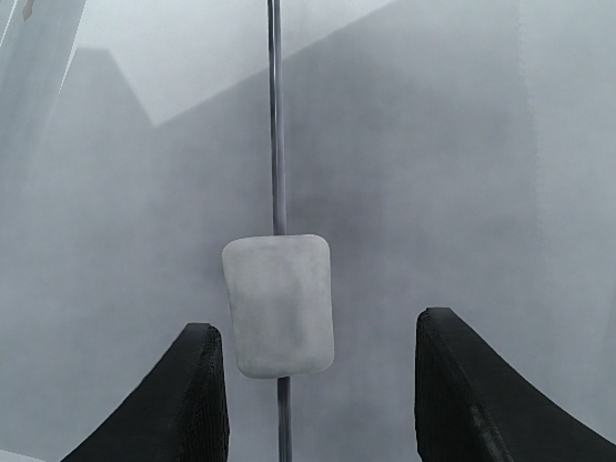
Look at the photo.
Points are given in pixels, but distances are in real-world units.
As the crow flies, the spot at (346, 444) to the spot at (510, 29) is 12.0 centimetres.
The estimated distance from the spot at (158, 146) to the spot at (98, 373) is 6.1 centimetres.
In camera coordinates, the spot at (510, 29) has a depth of 20.5 centimetres.
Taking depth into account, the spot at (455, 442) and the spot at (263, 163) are 11.7 centimetres apart.
